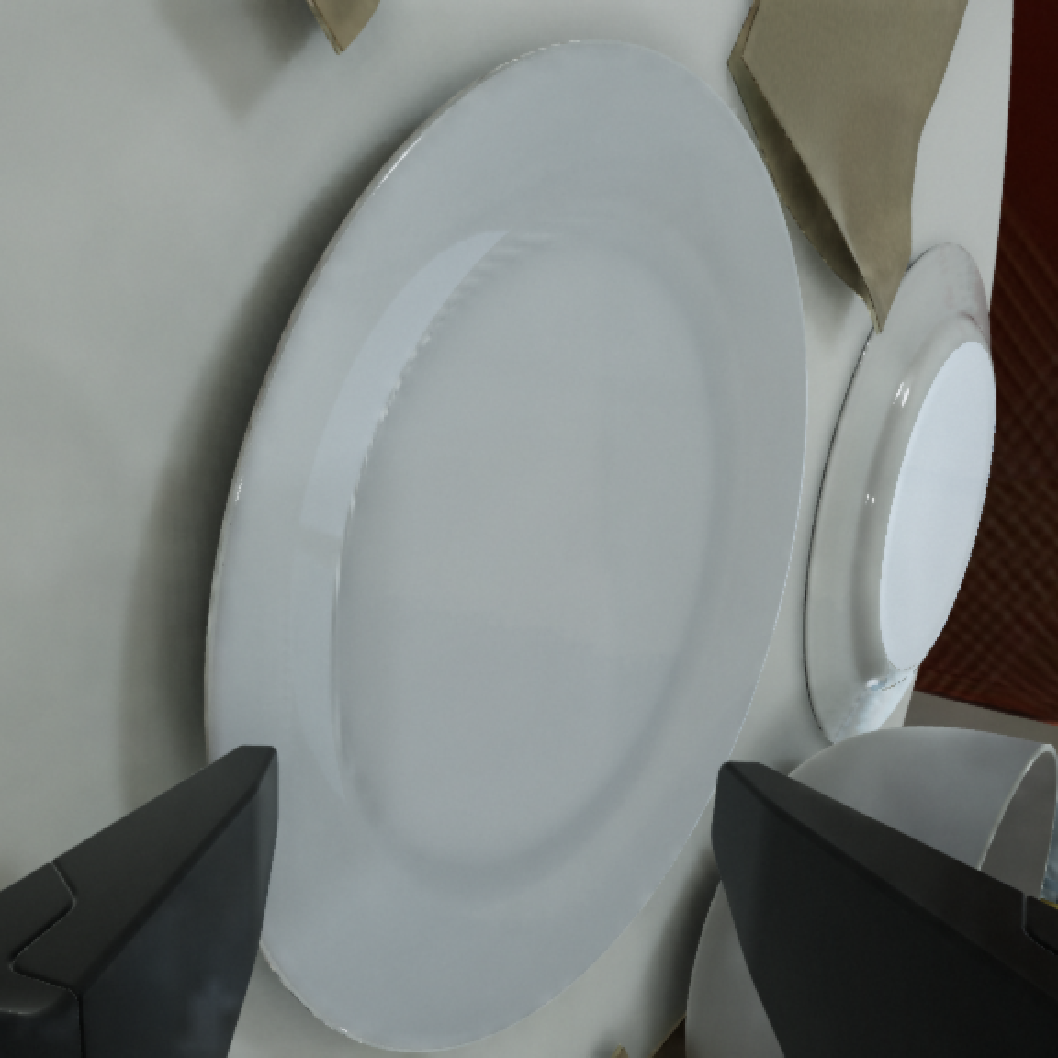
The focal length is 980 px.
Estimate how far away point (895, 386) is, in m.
0.315
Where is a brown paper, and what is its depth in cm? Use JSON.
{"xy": [820, 67], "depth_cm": 24.0}
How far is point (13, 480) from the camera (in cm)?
11.3
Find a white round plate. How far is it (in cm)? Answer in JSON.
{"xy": [928, 381], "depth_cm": 32.1}
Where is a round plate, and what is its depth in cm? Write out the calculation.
Pixel: (572, 302)
Endpoints: (380, 1048), (631, 44)
Apparent span = sqrt((631 - 380)^2 + (1048 - 44)^2) = 1035 px
Actual span: about 17.6 cm
Distance = focal length * actual span / apparent span = 980 * 17.6 / 1035 = 16.7 cm
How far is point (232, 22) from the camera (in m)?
0.123
